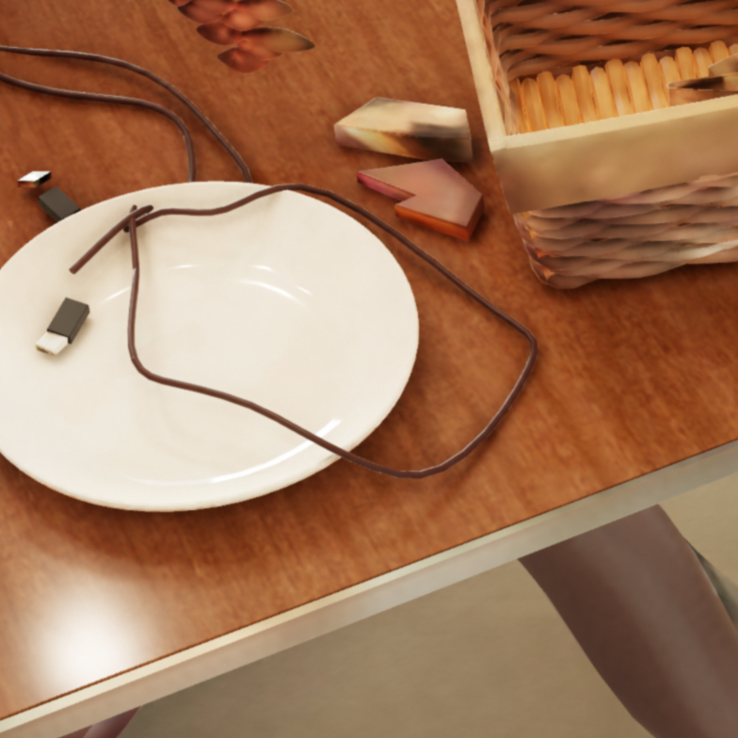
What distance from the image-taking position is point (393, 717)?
267.0 cm

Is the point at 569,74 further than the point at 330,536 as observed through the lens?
Yes

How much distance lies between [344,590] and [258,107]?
33.6 centimetres

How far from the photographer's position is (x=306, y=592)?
1.750 metres

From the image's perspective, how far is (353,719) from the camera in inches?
105.22

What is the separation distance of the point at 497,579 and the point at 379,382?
37.53 inches

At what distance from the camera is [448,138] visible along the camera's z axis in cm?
192.7

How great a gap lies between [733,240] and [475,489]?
192 mm

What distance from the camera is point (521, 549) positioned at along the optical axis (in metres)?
1.774

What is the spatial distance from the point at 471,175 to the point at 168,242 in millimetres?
160

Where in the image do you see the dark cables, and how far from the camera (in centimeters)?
[118,100], 199.0 centimeters

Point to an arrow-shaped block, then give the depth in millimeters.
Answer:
(413, 184), 1916 millimeters

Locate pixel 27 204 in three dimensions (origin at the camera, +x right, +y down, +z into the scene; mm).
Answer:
(-176, -85, 1948)

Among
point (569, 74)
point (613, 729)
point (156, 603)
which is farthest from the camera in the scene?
point (613, 729)

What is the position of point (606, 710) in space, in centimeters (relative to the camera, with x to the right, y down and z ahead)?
(16.7, 24.0, 265.6)

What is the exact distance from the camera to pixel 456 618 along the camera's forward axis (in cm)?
272.7

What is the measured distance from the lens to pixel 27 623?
1.754 m

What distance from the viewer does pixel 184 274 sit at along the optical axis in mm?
1892
